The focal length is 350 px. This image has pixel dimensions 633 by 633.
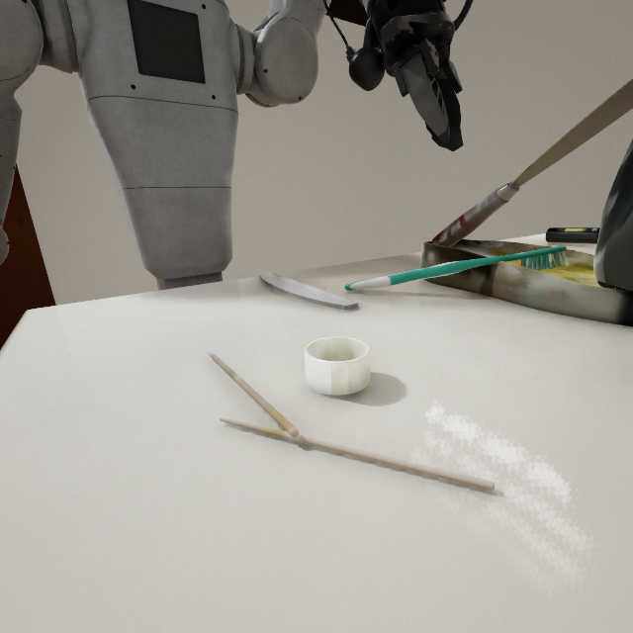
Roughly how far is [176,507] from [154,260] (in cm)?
51.8

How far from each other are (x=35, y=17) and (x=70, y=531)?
0.574 metres

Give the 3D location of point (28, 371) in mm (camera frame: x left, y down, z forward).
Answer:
(161, 31, 194)

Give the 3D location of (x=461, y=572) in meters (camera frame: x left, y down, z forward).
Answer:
(-0.034, 0.059, 0.081)

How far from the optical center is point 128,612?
0.247ft

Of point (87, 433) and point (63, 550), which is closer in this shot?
point (63, 550)

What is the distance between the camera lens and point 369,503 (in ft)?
0.328

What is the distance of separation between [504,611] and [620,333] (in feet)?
0.685

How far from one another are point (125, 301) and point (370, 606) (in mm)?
339

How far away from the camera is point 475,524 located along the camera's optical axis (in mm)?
92

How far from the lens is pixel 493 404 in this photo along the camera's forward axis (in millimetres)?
146

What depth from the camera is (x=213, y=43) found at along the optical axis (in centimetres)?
50.0

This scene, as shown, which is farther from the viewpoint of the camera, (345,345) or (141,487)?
(345,345)

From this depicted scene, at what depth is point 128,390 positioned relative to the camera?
169 millimetres

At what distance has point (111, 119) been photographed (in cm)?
46.7

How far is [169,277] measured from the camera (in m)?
0.573

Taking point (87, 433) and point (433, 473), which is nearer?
point (433, 473)
